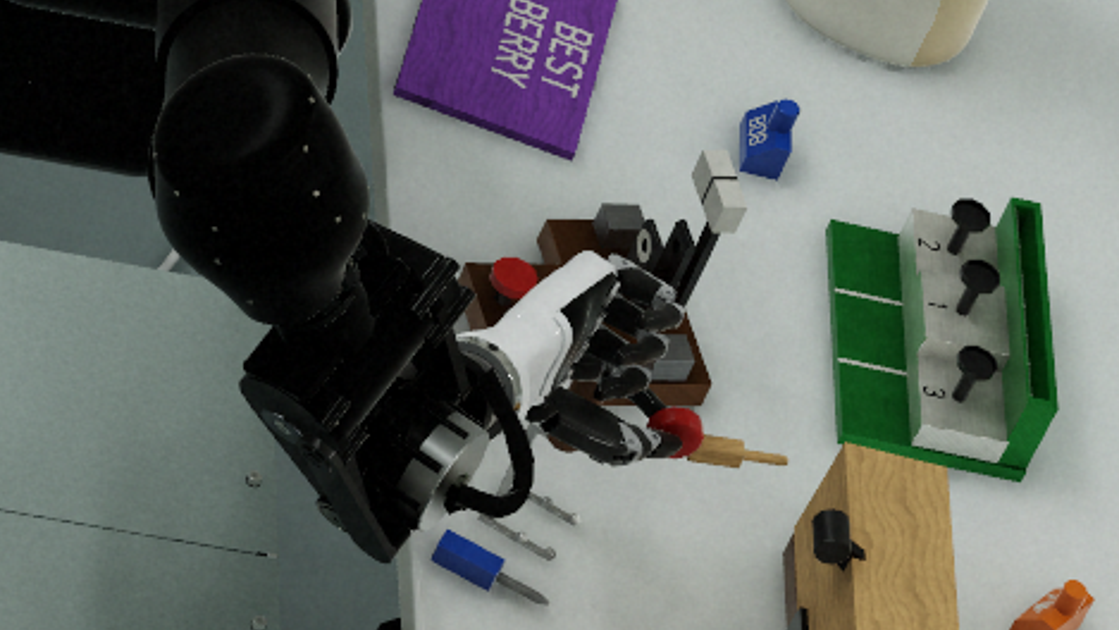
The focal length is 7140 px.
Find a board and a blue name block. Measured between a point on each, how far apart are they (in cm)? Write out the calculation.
Board: pixel (526, 13), depth: about 424.5 cm
Blue name block: pixel (767, 120), depth: about 423.0 cm
Difference in the image plane: about 15.7 cm
Depth difference = 424.5 - 423.0 = 1.5 cm
Total distance = sqrt(difference in the image plane^2 + depth difference^2) = sqrt(15.7^2 + 1.5^2) = 15.8 cm
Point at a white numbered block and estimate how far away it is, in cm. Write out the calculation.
Position in the image: (941, 289)
Edges: (833, 348), (1051, 336)
Size in the image = sqrt((1051 - 833)^2 + (348 - 336)^2) = 218 px
Actual size: about 12.7 cm
Depth = focal length * actual size / size in the image = 7140 * 12.7 / 218 = 416.0 cm
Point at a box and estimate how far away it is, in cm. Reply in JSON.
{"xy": [845, 624], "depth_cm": 387.2}
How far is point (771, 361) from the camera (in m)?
4.120
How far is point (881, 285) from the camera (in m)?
4.182
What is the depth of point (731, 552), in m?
4.002
